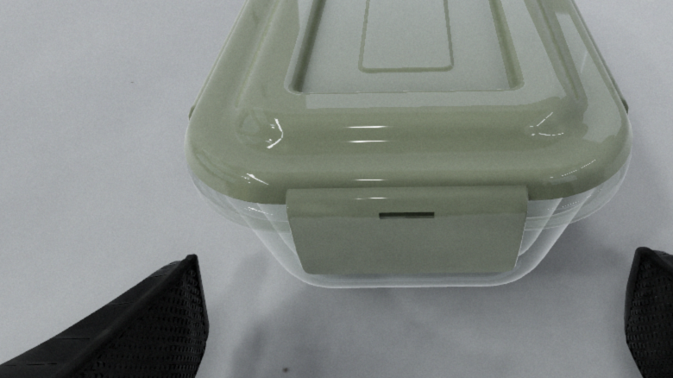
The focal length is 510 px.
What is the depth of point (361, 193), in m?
0.099
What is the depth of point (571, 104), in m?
0.108
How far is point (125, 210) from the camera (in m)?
0.172
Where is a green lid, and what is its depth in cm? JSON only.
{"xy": [405, 103], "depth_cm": 10.6}
